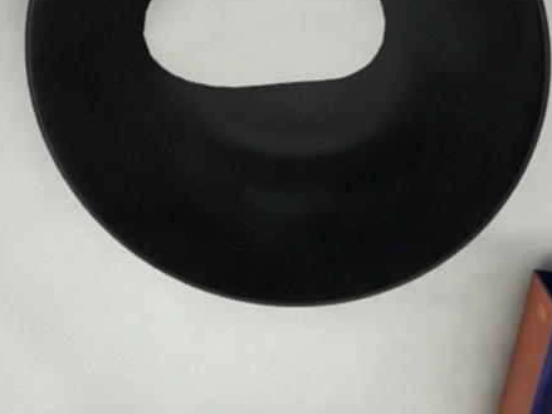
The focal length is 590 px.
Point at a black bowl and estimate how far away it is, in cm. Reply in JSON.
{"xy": [284, 185], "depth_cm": 26.3}
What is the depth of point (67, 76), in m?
0.218
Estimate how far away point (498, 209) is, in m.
0.201
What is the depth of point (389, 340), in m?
0.297
